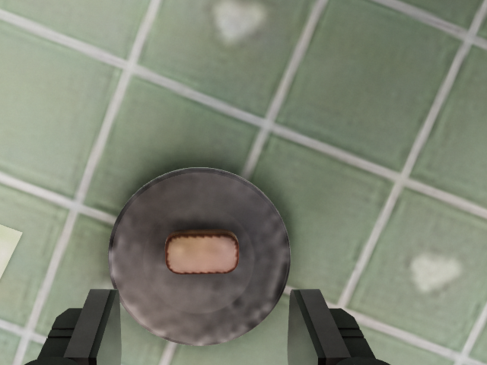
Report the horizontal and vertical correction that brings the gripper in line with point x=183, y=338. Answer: 0.6 centimeters to the left and 2.9 centimeters down should do it.
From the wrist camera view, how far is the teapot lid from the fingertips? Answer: Around 5.7 centimeters, I'd say.
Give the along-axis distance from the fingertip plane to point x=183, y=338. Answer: Close to 5.3 centimeters.
